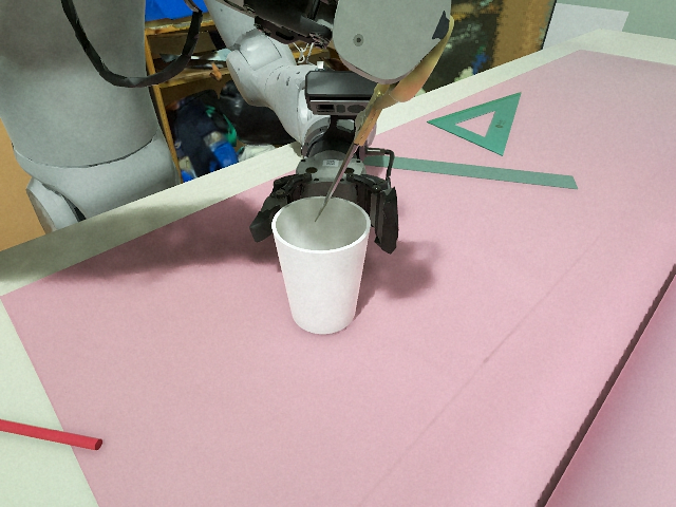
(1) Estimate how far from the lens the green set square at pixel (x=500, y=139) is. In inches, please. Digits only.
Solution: 28.9
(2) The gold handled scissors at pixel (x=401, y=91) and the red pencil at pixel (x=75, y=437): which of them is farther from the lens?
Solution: red pencil
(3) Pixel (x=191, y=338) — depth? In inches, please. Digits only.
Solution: 15.3
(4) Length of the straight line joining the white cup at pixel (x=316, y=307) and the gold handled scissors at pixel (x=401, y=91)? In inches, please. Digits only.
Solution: 8.4
